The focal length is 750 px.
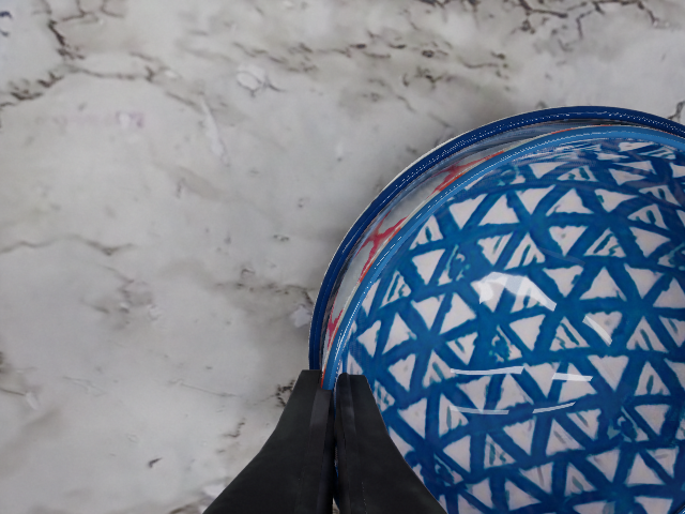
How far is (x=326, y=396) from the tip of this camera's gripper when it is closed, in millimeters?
22

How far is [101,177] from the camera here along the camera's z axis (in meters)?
0.20

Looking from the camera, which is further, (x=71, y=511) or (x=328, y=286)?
(x=71, y=511)

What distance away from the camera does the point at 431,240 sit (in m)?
0.20

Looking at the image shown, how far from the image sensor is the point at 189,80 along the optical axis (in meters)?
0.20

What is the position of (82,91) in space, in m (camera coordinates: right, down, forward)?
(-0.067, -0.043, 0.192)

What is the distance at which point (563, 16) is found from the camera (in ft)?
0.70

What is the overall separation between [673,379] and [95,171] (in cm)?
16.6

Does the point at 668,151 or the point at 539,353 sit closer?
the point at 668,151

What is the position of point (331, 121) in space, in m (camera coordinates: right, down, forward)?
(-0.003, -0.038, 0.210)

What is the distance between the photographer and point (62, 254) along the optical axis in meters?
0.21

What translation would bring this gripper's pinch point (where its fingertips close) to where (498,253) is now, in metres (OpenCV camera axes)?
(0.046, -0.038, 0.038)

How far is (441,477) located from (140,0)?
148 millimetres

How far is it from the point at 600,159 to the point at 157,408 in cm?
14.8

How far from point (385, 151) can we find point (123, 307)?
0.09 meters

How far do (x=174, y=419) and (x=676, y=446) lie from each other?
0.479 feet

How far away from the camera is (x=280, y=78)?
202mm

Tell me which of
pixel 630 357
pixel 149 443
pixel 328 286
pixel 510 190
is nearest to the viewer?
pixel 328 286

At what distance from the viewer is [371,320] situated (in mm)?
194

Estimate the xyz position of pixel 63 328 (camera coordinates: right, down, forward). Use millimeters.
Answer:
(-80, 20, 215)

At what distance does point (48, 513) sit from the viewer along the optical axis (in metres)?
0.24

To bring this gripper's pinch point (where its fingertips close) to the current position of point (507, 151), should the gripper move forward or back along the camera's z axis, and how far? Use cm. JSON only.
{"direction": "back", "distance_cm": 2.3}

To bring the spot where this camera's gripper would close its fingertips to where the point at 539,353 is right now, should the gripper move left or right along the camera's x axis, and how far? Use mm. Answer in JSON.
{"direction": "right", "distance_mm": 61}

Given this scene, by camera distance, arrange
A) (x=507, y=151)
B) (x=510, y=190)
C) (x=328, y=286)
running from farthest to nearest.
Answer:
(x=510, y=190) > (x=328, y=286) > (x=507, y=151)

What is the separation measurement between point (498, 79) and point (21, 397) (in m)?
0.17

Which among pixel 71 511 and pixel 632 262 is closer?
pixel 632 262

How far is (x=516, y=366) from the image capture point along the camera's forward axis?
0.717 ft
